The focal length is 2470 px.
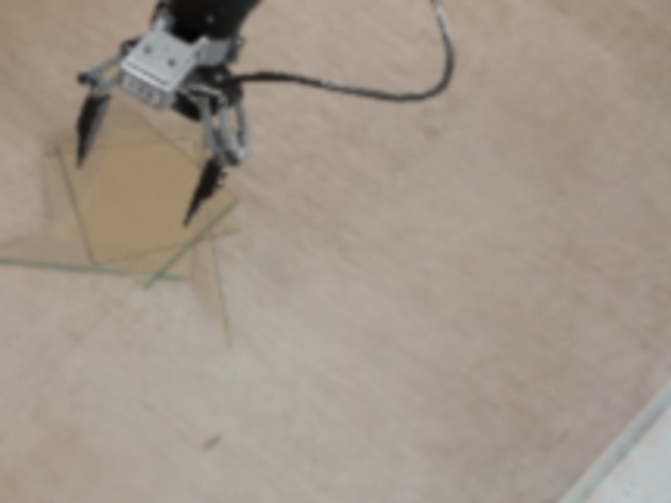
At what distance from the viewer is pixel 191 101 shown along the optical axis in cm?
170.4

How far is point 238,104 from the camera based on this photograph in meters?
1.783

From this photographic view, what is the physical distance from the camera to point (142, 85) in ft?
5.587

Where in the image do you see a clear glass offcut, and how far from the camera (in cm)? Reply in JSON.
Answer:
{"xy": [148, 182], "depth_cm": 185.2}

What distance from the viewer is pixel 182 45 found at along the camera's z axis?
67.66 inches

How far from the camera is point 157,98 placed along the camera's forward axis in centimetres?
170.4

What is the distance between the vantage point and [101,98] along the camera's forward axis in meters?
1.801
